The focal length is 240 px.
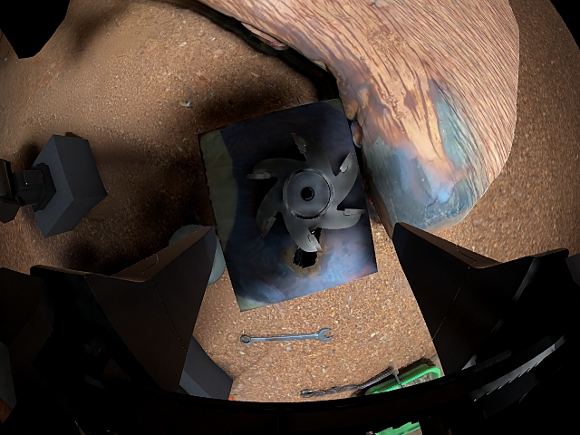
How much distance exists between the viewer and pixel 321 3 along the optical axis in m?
0.206

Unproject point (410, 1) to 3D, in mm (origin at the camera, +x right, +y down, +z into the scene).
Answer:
(166, -297, 211)

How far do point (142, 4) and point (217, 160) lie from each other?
0.548 meters

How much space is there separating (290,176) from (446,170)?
171mm

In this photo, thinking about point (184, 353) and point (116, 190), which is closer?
point (184, 353)

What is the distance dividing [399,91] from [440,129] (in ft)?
0.193

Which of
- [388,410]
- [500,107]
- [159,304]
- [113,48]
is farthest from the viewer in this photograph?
[113,48]

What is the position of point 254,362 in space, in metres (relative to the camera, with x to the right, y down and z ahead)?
(-0.071, 0.290, 0.424)

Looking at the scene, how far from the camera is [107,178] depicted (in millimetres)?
381

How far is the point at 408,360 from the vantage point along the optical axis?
1.477 ft

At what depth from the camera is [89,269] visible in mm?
406

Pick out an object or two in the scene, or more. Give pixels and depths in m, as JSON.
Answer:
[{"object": "silver open end wrench", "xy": [301, 337], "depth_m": 0.418}]

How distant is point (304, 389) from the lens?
1.483 ft

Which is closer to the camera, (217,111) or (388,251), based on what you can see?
(217,111)

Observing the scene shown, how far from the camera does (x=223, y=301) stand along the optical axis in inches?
16.39

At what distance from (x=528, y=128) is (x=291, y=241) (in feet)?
2.148

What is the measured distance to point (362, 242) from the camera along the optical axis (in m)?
0.169

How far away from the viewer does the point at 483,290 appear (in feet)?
0.179
